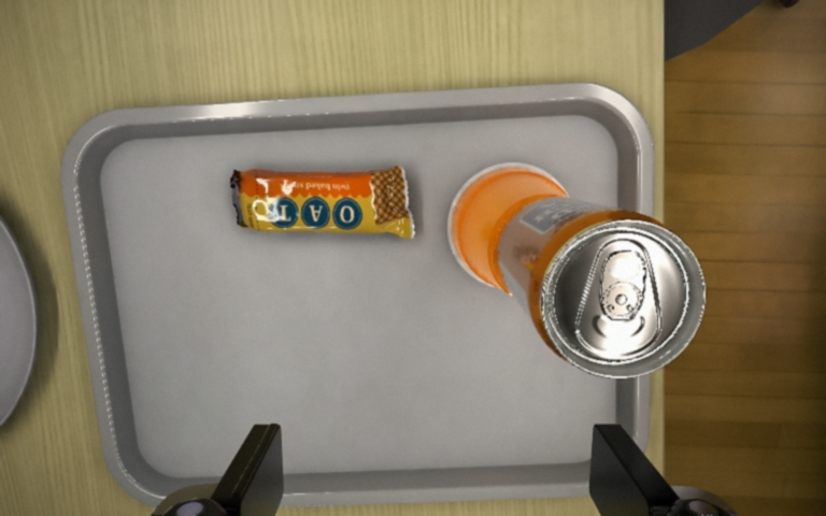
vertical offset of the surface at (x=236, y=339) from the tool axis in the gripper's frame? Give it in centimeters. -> Down by 5.4 cm
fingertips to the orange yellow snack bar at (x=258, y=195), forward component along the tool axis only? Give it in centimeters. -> 22.7 cm
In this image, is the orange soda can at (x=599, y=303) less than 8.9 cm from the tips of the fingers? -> Yes
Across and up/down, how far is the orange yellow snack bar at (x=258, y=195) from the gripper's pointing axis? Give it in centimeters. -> Left by 11.2 cm, then up by 5.7 cm
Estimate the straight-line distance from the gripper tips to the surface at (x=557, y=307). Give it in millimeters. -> 59 mm
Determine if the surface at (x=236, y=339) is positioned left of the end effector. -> Yes
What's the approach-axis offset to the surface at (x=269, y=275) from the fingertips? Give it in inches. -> 9.9 in
